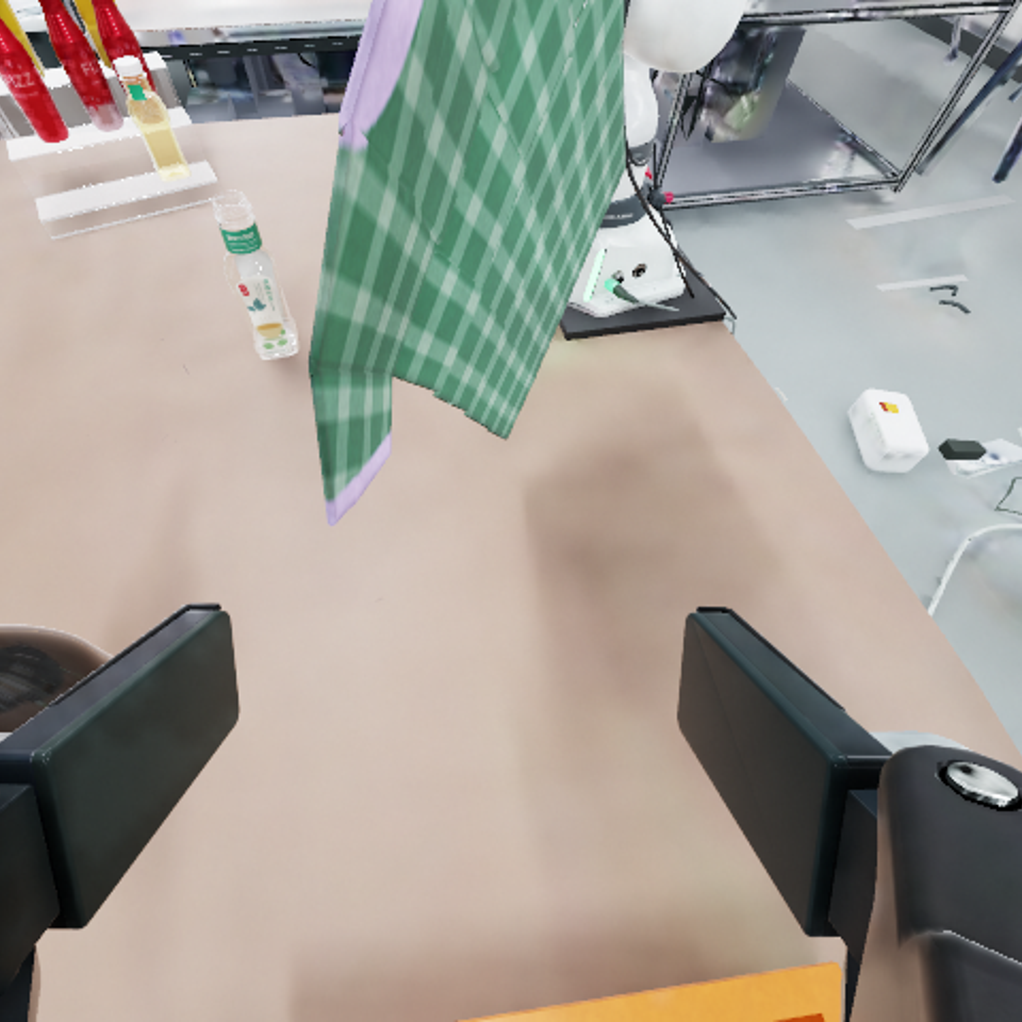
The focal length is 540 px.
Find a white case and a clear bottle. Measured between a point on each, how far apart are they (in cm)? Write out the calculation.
White case: pixel (876, 414), depth ≈ 156.7 cm
Clear bottle: pixel (267, 311), depth ≈ 69.4 cm
Offset across the image ≈ 141.4 cm
Depth offset = 156.7 - 69.4 = 87.3 cm
Total distance = sqrt(offset across the image^2 + depth offset^2) = sqrt(141.4^2 + 87.3^2) = 166.2 cm
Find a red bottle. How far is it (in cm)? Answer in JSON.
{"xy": [67, 28], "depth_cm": 81.0}
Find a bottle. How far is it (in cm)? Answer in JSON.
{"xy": [165, 154], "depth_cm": 91.1}
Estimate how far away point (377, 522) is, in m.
0.611
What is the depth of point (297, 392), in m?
0.719
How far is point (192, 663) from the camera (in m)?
0.079
